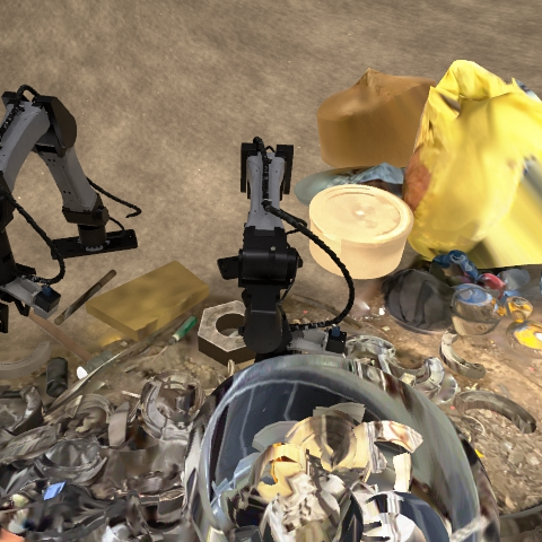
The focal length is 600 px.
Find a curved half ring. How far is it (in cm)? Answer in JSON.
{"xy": [445, 352], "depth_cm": 123.6}
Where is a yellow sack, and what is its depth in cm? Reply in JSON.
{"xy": [472, 120], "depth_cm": 135.1}
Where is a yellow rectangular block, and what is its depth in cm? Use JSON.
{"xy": [159, 299], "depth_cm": 129.4}
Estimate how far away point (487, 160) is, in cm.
138.4
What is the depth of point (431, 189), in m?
1.506
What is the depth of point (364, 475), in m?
0.775
